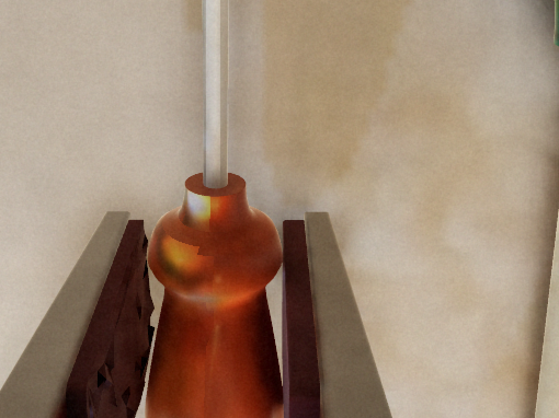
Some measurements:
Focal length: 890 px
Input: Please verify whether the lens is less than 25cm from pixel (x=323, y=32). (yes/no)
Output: Yes
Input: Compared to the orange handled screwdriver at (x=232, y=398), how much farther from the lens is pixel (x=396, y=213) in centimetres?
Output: 3.2
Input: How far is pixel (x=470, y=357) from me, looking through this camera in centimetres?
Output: 15.1
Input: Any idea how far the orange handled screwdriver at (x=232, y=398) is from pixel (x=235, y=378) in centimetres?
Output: 0.3
